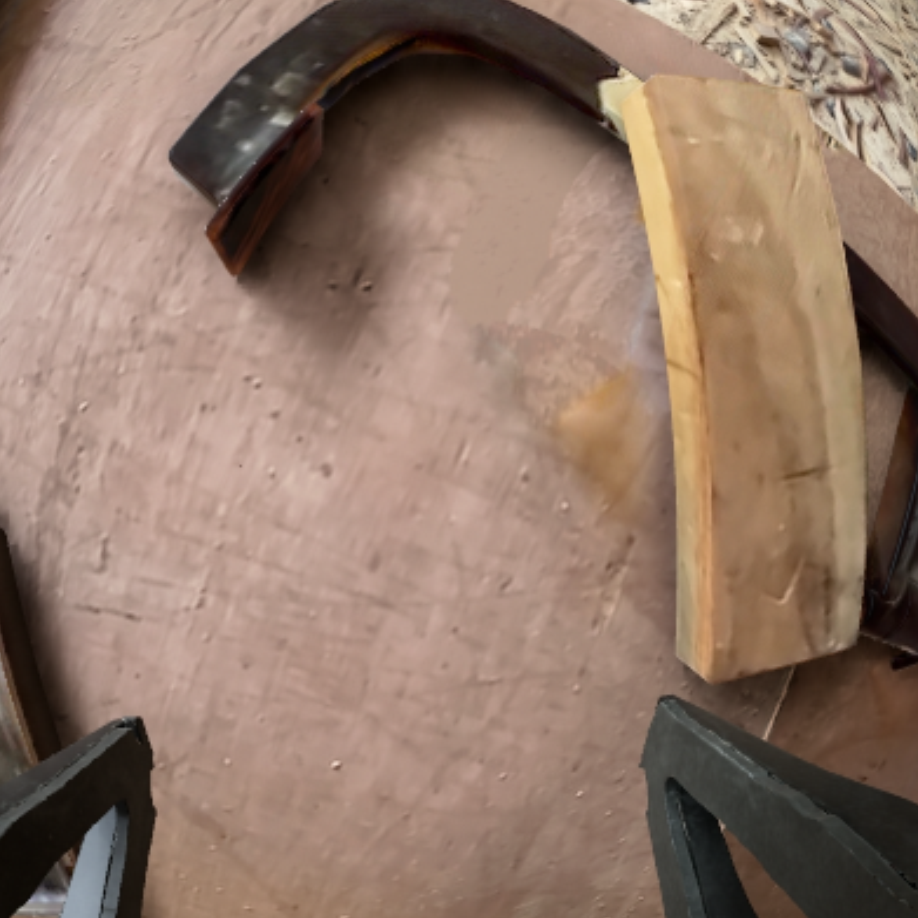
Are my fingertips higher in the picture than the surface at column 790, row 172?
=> no
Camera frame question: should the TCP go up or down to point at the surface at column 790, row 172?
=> up
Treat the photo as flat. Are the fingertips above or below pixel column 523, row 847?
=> above
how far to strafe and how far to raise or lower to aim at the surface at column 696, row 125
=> 79 mm to the right and 115 mm up
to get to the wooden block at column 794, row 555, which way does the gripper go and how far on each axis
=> 112 mm to the right, 4 mm up and 57 mm forward
